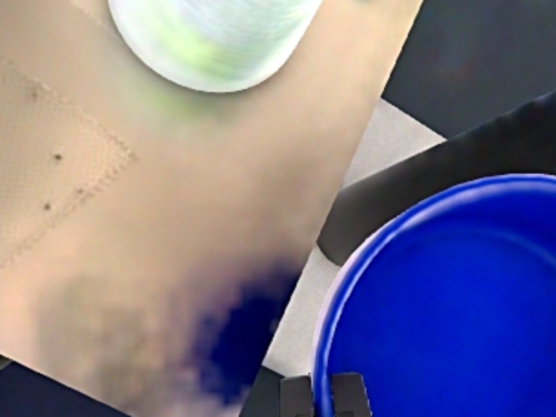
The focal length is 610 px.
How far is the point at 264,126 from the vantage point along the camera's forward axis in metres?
0.308

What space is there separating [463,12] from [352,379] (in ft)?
4.743

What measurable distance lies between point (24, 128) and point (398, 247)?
171 millimetres

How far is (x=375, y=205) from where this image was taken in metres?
0.763

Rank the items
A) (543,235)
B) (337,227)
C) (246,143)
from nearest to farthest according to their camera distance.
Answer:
1. (543,235)
2. (246,143)
3. (337,227)

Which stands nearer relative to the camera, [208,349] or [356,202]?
[208,349]

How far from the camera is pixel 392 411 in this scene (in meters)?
0.222

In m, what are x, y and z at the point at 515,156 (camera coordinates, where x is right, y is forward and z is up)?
(0.203, 0.517, 0.045)

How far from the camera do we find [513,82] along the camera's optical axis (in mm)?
1456

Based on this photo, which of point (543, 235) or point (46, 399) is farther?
point (46, 399)

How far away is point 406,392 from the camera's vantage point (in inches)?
8.75

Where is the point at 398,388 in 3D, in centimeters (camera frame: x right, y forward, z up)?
(4.3, 22.2, -6.5)

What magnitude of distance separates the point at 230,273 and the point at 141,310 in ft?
0.143

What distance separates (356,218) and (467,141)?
245mm

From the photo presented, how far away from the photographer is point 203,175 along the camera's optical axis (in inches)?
11.59

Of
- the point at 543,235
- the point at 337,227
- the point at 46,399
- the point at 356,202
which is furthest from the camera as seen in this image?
the point at 337,227

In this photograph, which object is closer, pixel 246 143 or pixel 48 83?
pixel 48 83

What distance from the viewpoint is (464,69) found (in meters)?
1.418

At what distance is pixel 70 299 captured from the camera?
26.8 centimetres

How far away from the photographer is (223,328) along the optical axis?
0.286 meters

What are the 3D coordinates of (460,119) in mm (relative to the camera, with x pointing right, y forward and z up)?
(420, 1390, 205)

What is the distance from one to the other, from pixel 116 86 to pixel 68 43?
2.9 centimetres
